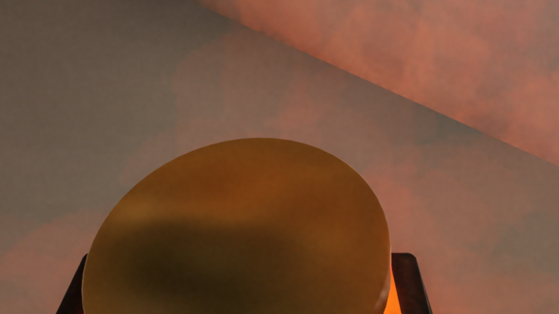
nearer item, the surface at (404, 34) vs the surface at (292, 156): surface at (292, 156)
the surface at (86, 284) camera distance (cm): 11.9
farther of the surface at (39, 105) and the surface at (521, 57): surface at (39, 105)
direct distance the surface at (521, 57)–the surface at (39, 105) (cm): 23.1
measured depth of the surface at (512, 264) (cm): 18.5
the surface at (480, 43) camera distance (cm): 20.3
